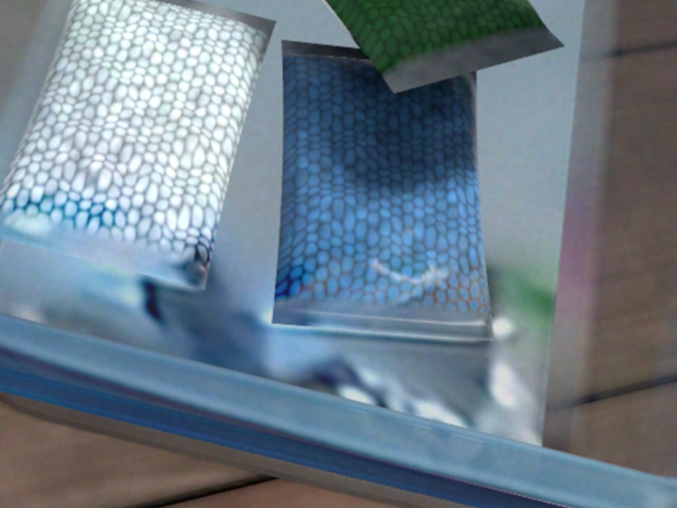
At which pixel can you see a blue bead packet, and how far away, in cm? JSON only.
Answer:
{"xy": [350, 260], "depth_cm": 22.8}

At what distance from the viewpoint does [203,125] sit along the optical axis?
0.772ft

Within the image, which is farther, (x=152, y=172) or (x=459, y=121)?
(x=459, y=121)

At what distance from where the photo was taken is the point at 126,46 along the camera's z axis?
23.9 cm

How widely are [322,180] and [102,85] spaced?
0.163ft

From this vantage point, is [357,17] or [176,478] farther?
[357,17]

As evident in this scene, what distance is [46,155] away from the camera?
227 millimetres

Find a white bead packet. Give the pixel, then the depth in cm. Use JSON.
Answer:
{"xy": [92, 184], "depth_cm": 22.5}

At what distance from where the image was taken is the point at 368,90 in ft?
0.810

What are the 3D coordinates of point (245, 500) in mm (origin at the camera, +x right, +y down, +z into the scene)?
(-18, 47, 218)

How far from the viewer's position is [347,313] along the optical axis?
23.2 centimetres

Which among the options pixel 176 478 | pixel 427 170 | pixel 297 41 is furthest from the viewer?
pixel 297 41

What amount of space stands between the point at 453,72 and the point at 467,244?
0.123 ft

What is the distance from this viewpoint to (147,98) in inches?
9.24

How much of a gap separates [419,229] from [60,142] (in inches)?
2.95

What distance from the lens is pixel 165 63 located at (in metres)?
0.239

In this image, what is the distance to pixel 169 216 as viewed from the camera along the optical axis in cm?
22.6

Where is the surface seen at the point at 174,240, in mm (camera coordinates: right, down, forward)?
(-33, -3, 227)
